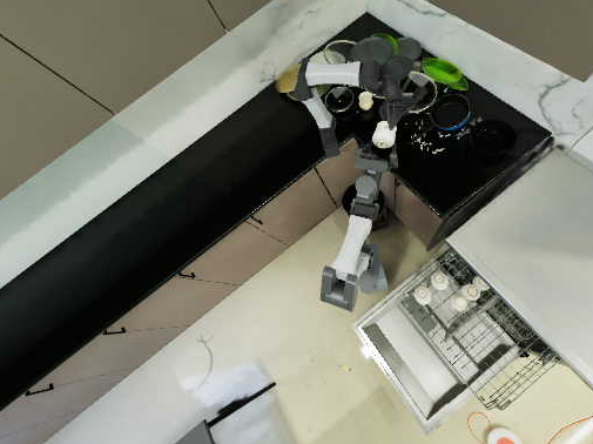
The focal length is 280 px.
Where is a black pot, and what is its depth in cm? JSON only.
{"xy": [484, 145], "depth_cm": 116.2}
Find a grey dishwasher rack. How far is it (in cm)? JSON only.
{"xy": [466, 318], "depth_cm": 124.9}
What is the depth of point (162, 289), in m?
1.423
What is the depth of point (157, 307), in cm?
152.3
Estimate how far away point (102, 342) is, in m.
1.444
